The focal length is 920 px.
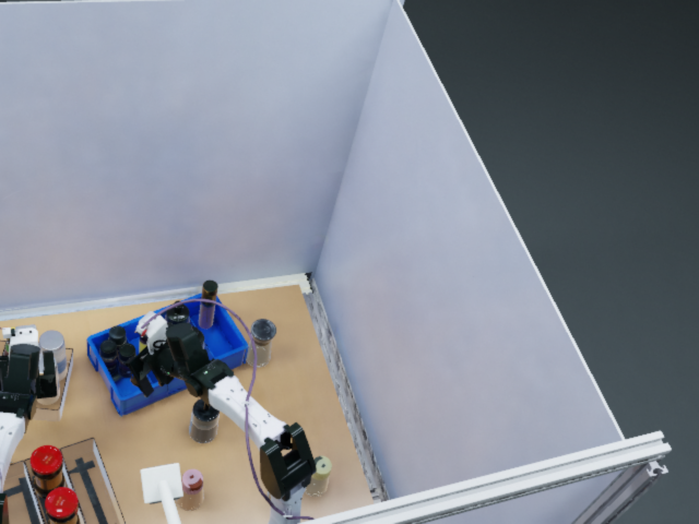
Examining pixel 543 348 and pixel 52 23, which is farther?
pixel 52 23

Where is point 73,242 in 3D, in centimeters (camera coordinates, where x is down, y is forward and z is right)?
(-4.6, 219.4, -66.5)

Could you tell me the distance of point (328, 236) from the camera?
96.55 inches

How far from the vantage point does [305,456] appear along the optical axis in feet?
5.78

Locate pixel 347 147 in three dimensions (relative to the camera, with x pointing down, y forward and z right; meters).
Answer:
(-0.274, 2.207, -0.004)

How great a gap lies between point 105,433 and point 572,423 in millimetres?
1182

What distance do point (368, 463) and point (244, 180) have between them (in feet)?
2.48

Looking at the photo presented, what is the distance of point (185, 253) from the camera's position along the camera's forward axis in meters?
2.35

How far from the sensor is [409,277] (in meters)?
1.97

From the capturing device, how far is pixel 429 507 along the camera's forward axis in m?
1.12

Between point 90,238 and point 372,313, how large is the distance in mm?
706

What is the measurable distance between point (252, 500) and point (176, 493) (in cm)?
107.5

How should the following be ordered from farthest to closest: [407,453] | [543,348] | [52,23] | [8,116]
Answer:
1. [407,453]
2. [8,116]
3. [52,23]
4. [543,348]

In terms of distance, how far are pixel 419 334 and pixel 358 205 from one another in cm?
40.5

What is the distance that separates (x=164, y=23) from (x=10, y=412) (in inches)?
31.27

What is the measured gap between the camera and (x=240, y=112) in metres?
2.01

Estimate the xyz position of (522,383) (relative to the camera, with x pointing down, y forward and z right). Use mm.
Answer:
(207, 1568, 294)

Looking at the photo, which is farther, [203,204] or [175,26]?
[203,204]

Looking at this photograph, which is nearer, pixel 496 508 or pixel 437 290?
pixel 496 508

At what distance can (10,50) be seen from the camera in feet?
5.62

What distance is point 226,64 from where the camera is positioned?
1.89 m

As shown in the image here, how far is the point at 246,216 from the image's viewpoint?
2.30 meters

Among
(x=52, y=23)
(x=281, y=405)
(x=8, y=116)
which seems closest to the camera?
(x=52, y=23)
